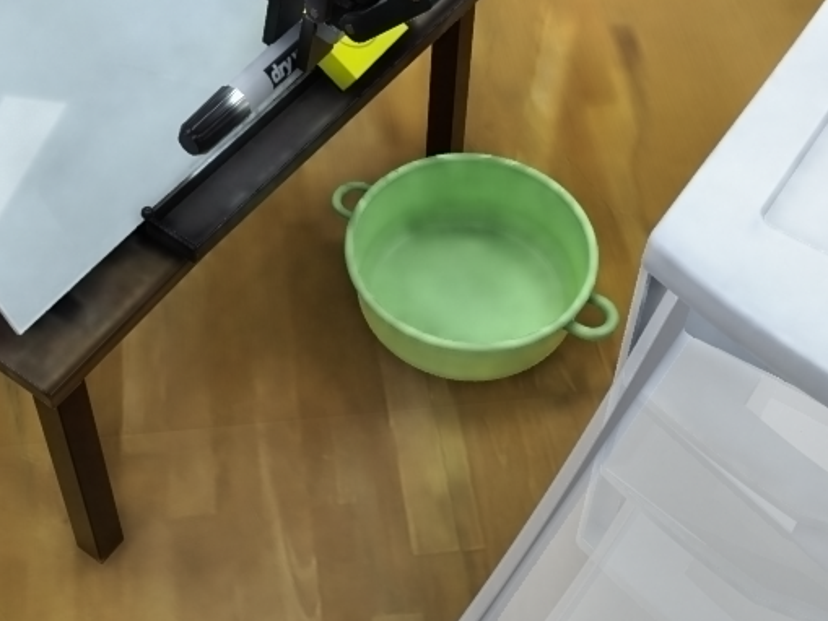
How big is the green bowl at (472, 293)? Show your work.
True size ≈ 15.6 cm
Edges: (359, 301), (591, 226)
Size in pixels = sqrt((591 - 359)^2 + (301 - 226)^2) = 244 px
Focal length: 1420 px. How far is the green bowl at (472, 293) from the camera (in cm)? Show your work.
Distance = focal length * true size / size in pixels = 1420 * 15.6 / 244 = 90.8 cm
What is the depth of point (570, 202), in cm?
89.9
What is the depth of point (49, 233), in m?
0.673
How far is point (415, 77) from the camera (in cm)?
106.1
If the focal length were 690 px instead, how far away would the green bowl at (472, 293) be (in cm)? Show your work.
Distance = focal length * true size / size in pixels = 690 * 15.6 / 244 = 44.1 cm
